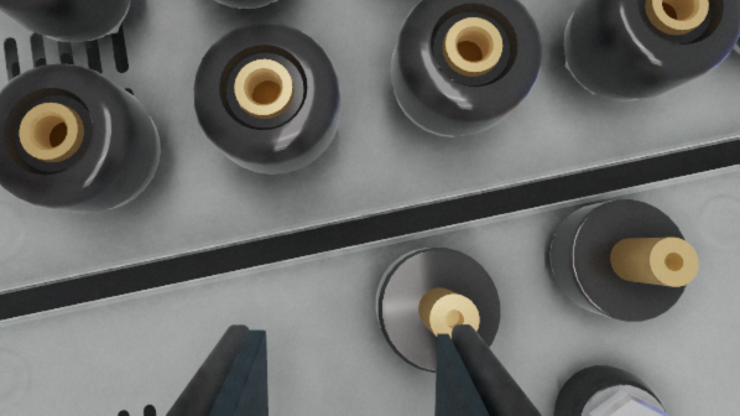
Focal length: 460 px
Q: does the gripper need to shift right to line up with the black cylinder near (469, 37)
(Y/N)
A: Y
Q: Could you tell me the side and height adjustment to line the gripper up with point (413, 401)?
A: right: 19 millimetres / down: 32 millimetres
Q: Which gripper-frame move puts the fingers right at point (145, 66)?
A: left: 57 millimetres / up: 63 millimetres / forward: 55 millimetres
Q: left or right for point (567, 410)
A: right
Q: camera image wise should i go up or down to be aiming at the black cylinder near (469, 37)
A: up
